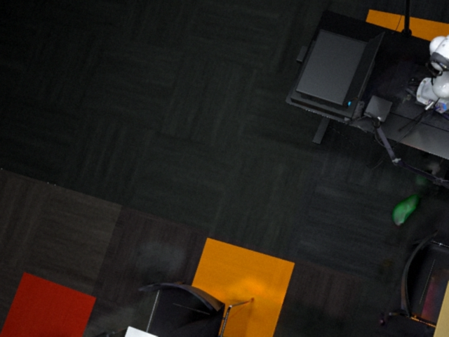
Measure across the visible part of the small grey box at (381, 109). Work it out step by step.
Real size ≈ 12.4 cm
Edge pixels: (368, 103), (389, 113)
Size in the image = √((389 - 368)² + (113 - 103)²) = 23 px
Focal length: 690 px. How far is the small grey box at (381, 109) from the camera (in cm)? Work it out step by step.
Distance = focal length × real size / size in the image = 690 × 12.4 / 23 = 372.0 cm
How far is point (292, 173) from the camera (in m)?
4.640
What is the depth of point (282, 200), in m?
4.615
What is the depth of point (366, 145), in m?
4.568
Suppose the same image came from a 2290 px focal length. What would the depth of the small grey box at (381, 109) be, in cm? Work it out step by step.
Distance = focal length × real size / size in the image = 2290 × 12.4 / 23 = 1234.6 cm
